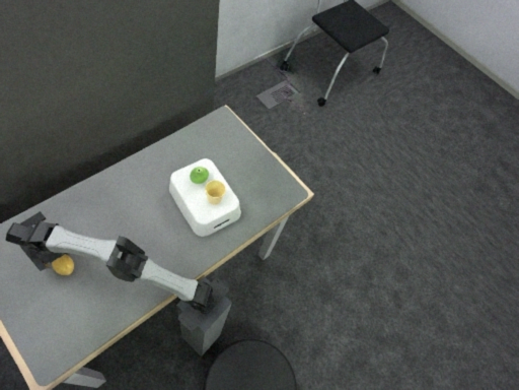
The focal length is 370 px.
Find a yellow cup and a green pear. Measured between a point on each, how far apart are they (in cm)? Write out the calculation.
Yellow cup: pixel (217, 192), depth ≈ 144.4 cm
Green pear: pixel (201, 172), depth ≈ 139.2 cm
Offset across the image ≈ 9.3 cm
Depth offset = 144.4 - 139.2 = 5.2 cm
Total distance = sqrt(offset across the image^2 + depth offset^2) = sqrt(9.3^2 + 5.2^2) = 10.7 cm
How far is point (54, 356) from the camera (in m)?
1.19
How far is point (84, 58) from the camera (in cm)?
132.1
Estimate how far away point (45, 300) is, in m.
1.27
